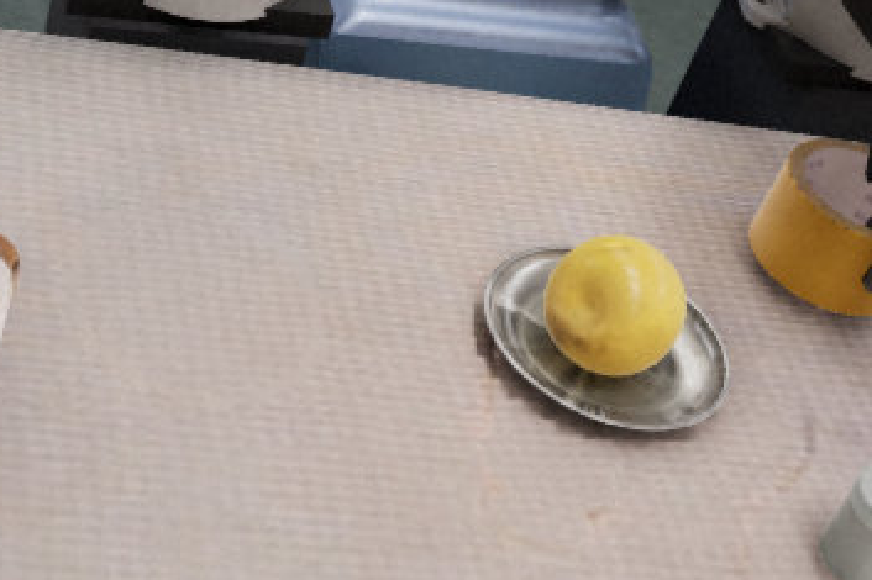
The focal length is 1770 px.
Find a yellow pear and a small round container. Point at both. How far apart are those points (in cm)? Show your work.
Yellow pear: at (586, 312), depth ≈ 91.2 cm
Small round container: at (853, 568), depth ≈ 86.1 cm
Gap in the image plane ≈ 17.1 cm
Depth gap = 91.2 - 86.1 = 5.1 cm
Total distance = sqrt(gap in the image plane^2 + depth gap^2) = sqrt(17.1^2 + 5.1^2) = 17.8 cm
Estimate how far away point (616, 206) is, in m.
1.066
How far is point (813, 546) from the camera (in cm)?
88.6
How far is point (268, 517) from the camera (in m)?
0.817
